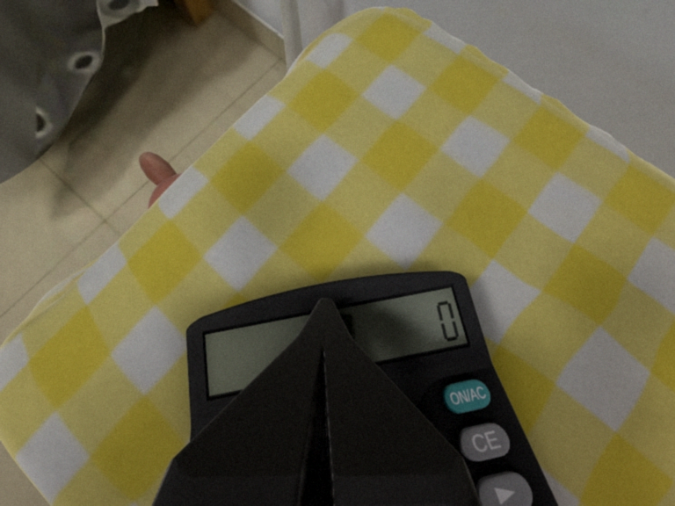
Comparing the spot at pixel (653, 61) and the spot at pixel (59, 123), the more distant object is the spot at pixel (59, 123).
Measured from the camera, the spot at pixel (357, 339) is 12 cm away.
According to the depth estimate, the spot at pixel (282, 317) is 12 cm from the camera.
